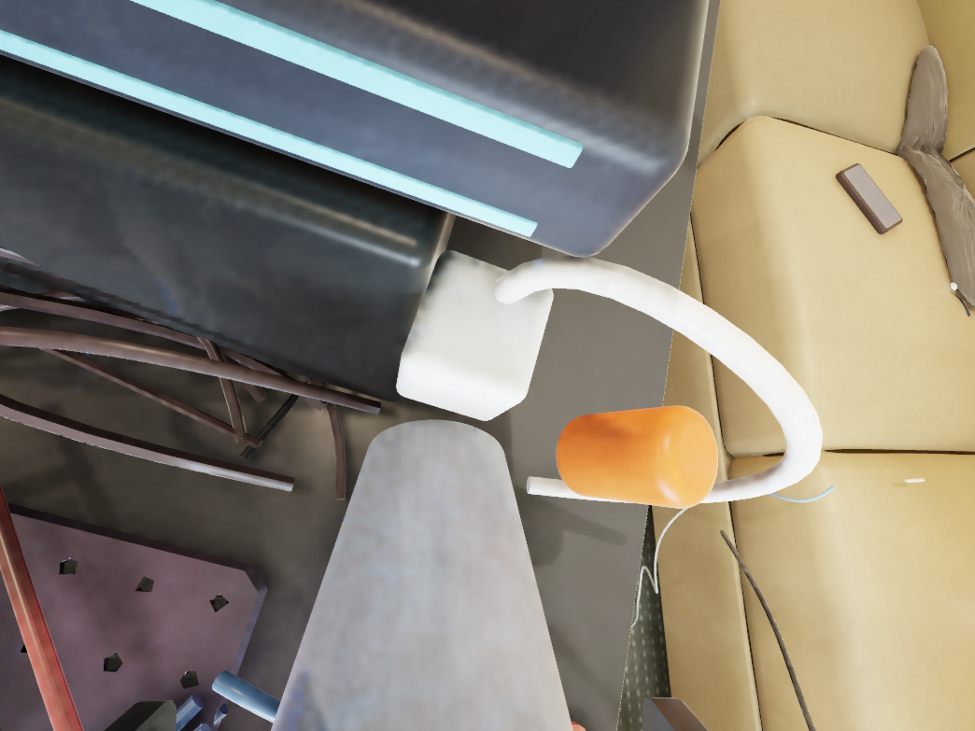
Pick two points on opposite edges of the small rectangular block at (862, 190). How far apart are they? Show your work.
True size ≈ 12.3 cm
Edge pixels: (845, 168), (892, 228)
Size in the image = sqrt((892 - 845)^2 + (228 - 168)^2) = 76 px
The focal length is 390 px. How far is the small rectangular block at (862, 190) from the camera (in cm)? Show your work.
Distance from the camera = focal length * true size / size in the image = 390 * 12.3 / 76 = 63.1 cm
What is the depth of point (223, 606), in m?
0.14
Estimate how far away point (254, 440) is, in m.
0.16
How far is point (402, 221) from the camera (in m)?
0.07
